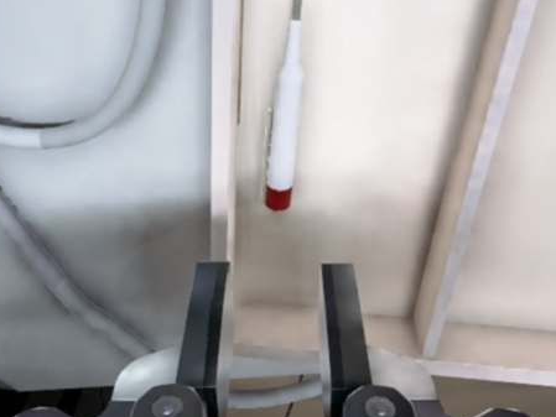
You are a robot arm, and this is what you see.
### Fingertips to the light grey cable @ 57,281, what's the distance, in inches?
6.0 in

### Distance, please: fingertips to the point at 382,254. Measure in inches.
4.6 in

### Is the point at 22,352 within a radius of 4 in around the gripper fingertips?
No

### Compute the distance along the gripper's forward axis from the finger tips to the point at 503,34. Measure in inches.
2.9 in

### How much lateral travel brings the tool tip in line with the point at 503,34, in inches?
Right 2.6 in

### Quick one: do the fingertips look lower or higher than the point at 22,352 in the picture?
Higher

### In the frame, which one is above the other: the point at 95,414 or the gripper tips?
The gripper tips

